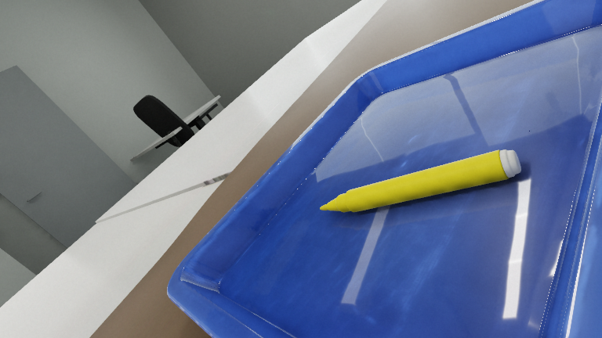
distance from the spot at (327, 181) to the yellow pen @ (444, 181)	4.9 inches
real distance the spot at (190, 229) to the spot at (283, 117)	10.9 inches
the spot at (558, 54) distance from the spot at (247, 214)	10.6 inches
